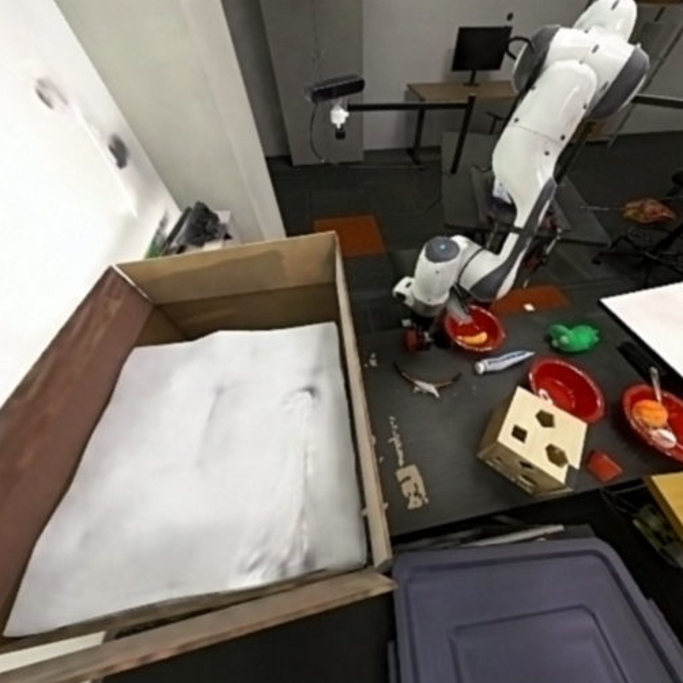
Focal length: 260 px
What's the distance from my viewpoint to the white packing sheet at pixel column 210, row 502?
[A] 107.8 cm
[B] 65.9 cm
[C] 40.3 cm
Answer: [C] 40.3 cm
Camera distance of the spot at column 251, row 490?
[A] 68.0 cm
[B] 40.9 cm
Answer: [B] 40.9 cm
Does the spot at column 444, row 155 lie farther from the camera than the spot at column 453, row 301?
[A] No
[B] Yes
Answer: [B] Yes
